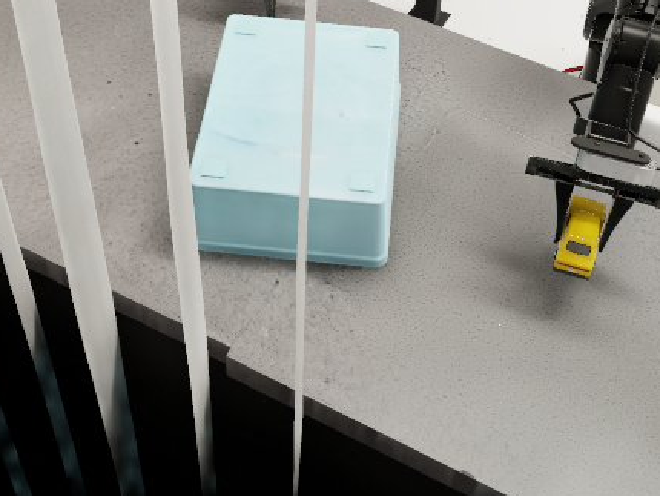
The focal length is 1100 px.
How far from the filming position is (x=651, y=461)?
1.114 meters

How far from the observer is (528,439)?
112.4 cm

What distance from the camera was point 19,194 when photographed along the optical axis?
1311 mm

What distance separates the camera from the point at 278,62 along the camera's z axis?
133.1cm

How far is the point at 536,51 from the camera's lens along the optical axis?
1679 mm

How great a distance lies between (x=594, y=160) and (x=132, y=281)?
520mm

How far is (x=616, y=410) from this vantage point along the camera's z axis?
45.31 inches

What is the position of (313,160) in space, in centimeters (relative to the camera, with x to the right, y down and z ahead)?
(-1.8, -9.8, 122.7)

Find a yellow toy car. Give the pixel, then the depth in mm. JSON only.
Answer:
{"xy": [567, 254], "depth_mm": 1186}

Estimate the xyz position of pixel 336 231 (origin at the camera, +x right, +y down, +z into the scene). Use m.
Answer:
(0.008, -0.019, 1.226)

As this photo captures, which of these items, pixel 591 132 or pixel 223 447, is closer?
pixel 591 132

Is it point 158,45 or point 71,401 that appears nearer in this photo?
point 158,45

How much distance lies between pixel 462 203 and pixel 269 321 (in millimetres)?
292

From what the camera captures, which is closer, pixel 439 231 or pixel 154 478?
pixel 439 231

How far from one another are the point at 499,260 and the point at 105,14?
66.3 cm

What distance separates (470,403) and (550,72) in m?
0.550

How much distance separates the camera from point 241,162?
4.006 feet

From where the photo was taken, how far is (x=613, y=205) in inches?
46.31
